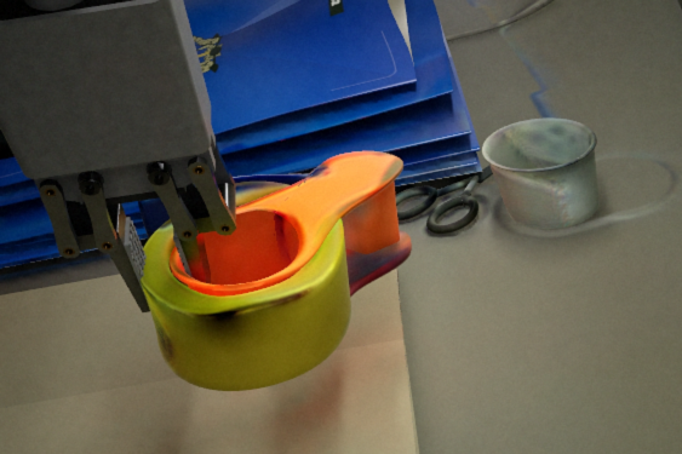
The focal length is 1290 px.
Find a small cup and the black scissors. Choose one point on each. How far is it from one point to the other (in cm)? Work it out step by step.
Small cup: pixel (563, 171), depth ≈ 88.6 cm
Black scissors: pixel (487, 172), depth ≈ 99.1 cm
Gap across the image ≈ 4.5 cm
Depth gap = 99.1 − 88.6 = 10.5 cm
Straight-line distance = √(gap across the image² + depth gap²) = √(4.5² + 10.5²) = 11.4 cm
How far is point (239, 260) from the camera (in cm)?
76.3
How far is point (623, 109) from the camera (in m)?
1.040
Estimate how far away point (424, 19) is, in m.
1.081
